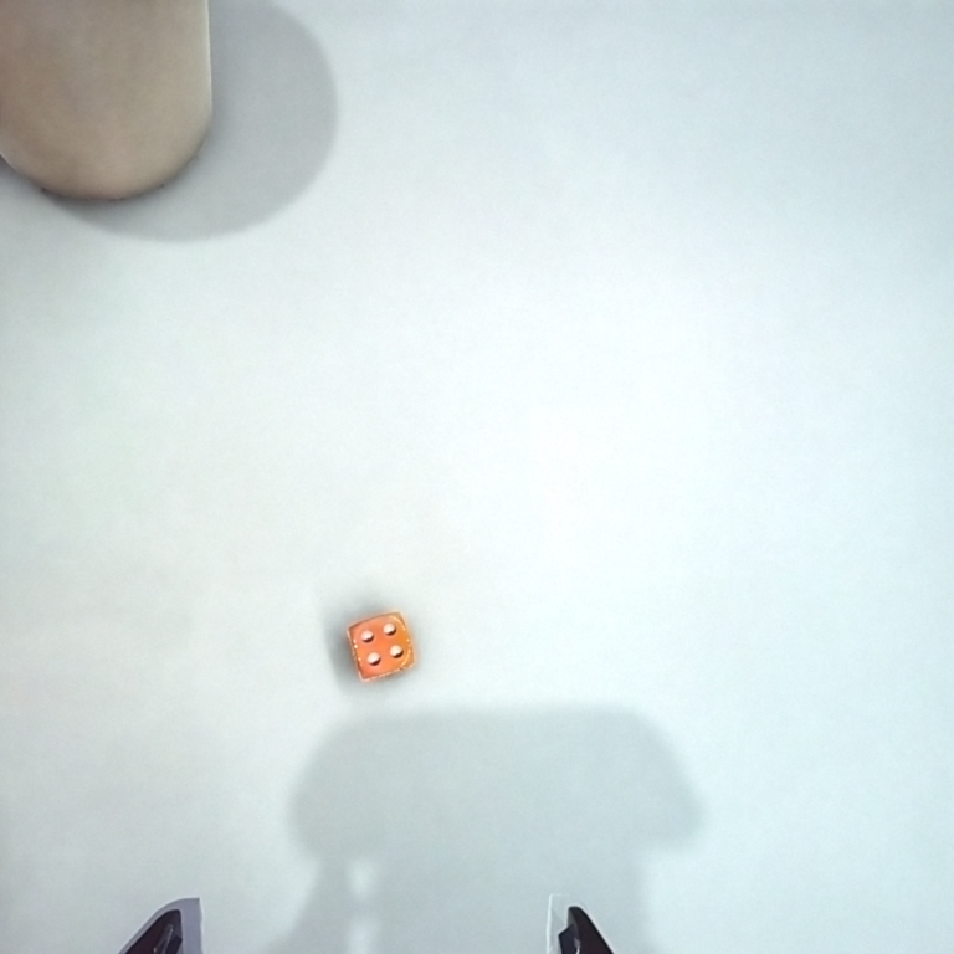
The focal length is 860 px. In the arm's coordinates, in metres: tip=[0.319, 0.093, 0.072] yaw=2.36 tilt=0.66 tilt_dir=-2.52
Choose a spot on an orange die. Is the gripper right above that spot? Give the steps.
Orange die: at (383, 655)
Spot straight below the gripper: (361, 834)
Gap right in the picture ≈ 0.003 m
Gap up in the picture ≈ 0.037 m
Picture right, in the arm's axes = (cos(yaw), sin(yaw)) = (cos(2.36), sin(2.36)) = (-0.710, 0.704)
Picture up, in the arm's axes = (-sin(yaw), cos(yaw)) = (-0.704, -0.710)
Move = gap right × picture right + gap up × picture up = 0.003 × (-0.710, 0.704) + 0.037 × (-0.704, -0.710) = (-0.028, -0.024) m
Target = tip + move = (0.319, 0.093) + (-0.028, -0.024) = (0.291, 0.069) m
Length of the move = √((-0.028)² + (-0.024)²) = 0.037 m
Lined up (within 0.02 m)? 0.037 ≥ 0.02, so no
